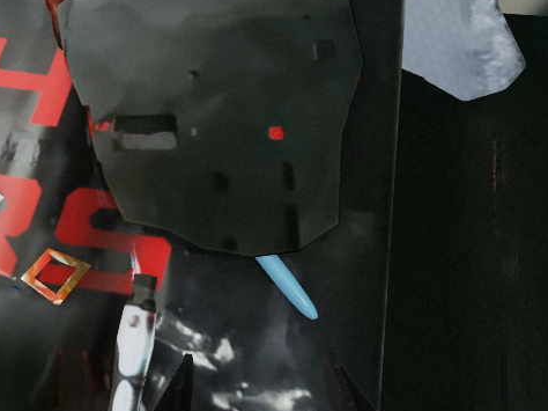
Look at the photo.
Estimate the camera's range to the light blue handle near (288,286). I need it in cm. Roughly is fine. 23 cm
distance from camera to the surface at (337,93) (cm)? Roughly is fine. 27 cm
Assess if the surface at (457,53) is at a larger distance from the camera than the surface at (252,131). yes
I'm wondering how far the surface at (337,93) is from the light blue handle near (288,286). I need it in cm. Roughly is fine. 11 cm
Let me know the depth of the surface at (327,361). I need it in cm. Roughly is fine. 13 cm
